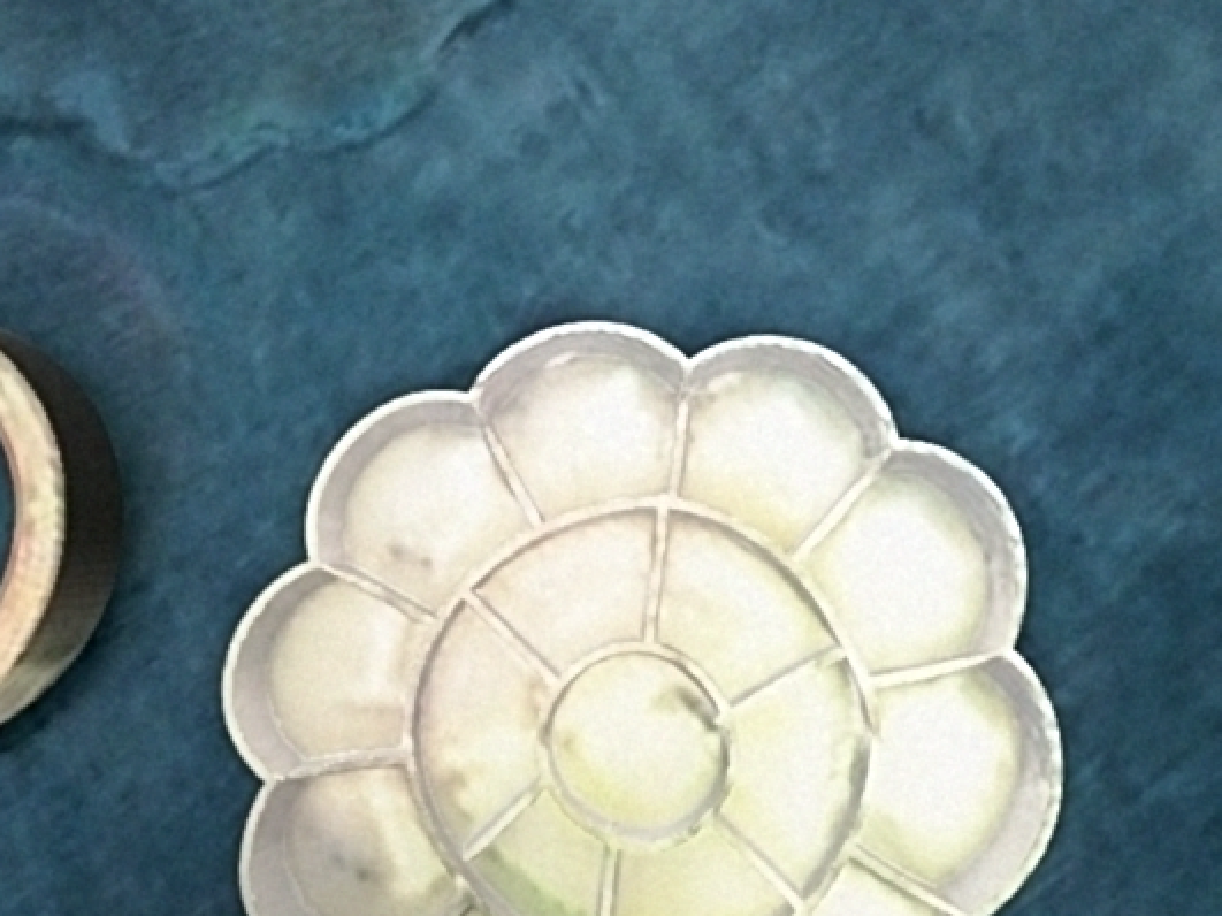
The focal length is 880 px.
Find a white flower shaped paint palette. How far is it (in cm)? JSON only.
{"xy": [590, 604], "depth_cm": 19.3}
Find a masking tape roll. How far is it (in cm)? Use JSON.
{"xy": [70, 507], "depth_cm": 17.9}
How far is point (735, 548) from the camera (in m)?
0.20
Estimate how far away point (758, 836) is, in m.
0.19
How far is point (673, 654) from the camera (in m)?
0.19
